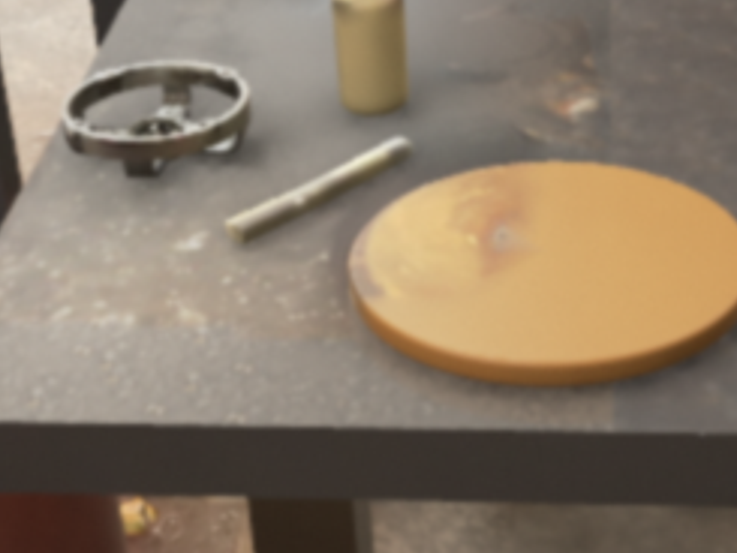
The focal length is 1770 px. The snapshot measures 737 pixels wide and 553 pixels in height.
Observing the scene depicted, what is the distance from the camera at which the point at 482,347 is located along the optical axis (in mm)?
806

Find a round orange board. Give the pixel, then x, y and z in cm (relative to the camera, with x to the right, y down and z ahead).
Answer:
[585, 302], at (10.2, 1.2, 83.4)

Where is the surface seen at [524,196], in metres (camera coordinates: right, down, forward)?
(0.082, -0.042, 0.928)

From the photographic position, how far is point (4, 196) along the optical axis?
1389 mm

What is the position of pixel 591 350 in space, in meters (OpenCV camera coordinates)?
(0.101, 0.033, 0.798)

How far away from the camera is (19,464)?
0.816 meters

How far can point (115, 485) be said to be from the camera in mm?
816

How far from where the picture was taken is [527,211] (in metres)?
0.913

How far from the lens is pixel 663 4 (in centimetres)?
117.7

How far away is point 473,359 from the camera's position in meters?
0.800

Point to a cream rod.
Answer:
(263, 214)

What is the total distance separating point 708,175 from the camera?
37.97 inches
